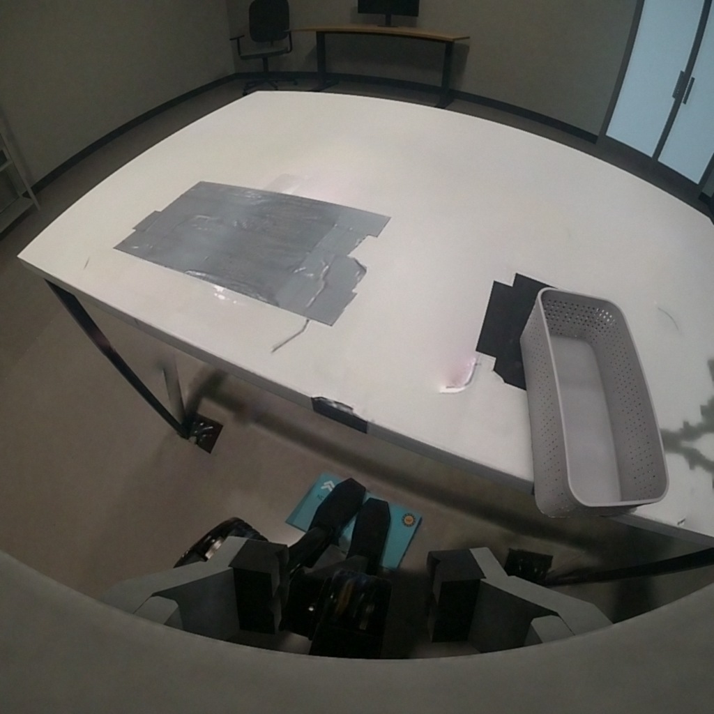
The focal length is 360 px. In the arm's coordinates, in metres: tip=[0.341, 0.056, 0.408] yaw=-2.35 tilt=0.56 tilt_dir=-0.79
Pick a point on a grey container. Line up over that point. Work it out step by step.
Grey container: pixel (606, 391)
Going straight down, the gripper lands at: (356, 572)
Offset right in the image ≈ 0.208 m
Offset up in the image ≈ 0.130 m
Image right, in the arm's axes = (cos(yaw), sin(yaw)) = (cos(-2.35), sin(-2.35)) = (-0.703, -0.711)
Image up, in the arm's axes = (-sin(yaw), cos(yaw)) = (0.711, -0.703)
Move = offset right × image right + offset up × image up = 0.208 × (-0.703, -0.711) + 0.130 × (0.711, -0.703) = (-0.054, -0.239) m
Target = tip + move = (0.341, 0.056) + (-0.054, -0.239) = (0.287, -0.183) m
Length of the move = √((-0.054)² + (-0.239)²) = 0.245 m
Lined up before the move (within 0.02 m)? 0.245 ≥ 0.02, so no
